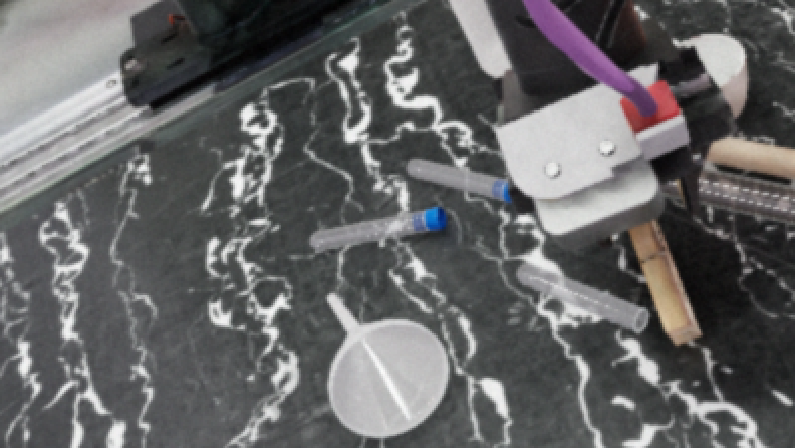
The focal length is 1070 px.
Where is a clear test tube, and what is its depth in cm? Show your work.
Location: (575, 292)
Opposite edges: (518, 271), (647, 323)
Size in the image = √((647 − 518)² + (323 − 271)²) = 139 px
Real size ≈ 7.3 cm
Distance = focal length × real size ÷ size in the image = 1070 × 7.3 ÷ 139 = 56.2 cm
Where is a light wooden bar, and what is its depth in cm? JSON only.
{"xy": [645, 244], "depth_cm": 51.5}
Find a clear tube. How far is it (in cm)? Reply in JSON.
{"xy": [462, 181], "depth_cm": 61.7}
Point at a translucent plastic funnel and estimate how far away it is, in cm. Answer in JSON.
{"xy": [364, 380], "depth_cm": 54.4}
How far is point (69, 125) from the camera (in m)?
0.86
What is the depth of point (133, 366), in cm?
63.7
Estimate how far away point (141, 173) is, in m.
0.77
